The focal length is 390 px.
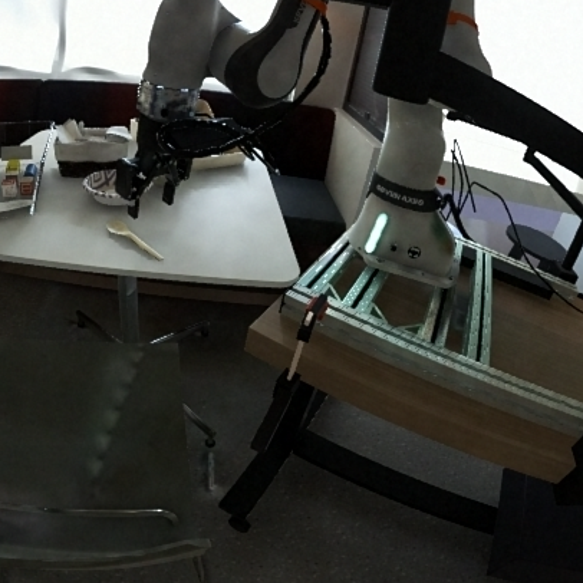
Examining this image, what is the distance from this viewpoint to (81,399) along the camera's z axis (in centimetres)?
68.4

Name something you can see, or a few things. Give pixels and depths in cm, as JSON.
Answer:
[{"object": "chair", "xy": [10, 470], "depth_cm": 53.6}]

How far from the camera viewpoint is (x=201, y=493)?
100.8cm

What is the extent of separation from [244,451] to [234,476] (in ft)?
0.310

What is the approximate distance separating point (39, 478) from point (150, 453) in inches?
8.45

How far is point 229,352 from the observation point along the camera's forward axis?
1487 millimetres

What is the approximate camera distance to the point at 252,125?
65.25 inches

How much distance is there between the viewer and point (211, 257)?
2.152 ft

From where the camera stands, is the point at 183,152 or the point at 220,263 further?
the point at 220,263

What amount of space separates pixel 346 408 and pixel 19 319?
4.281 ft

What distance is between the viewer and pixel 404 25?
0.151 metres

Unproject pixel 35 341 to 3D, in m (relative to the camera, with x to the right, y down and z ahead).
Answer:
(-0.549, 0.130, 0.728)

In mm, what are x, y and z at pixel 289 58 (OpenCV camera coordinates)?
(-2, -280, 416)

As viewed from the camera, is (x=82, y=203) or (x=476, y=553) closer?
(x=82, y=203)

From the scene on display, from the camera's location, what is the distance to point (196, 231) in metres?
0.715

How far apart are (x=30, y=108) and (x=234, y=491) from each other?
1.818m

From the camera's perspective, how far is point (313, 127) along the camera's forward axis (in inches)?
66.93

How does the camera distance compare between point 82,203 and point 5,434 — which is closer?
point 5,434
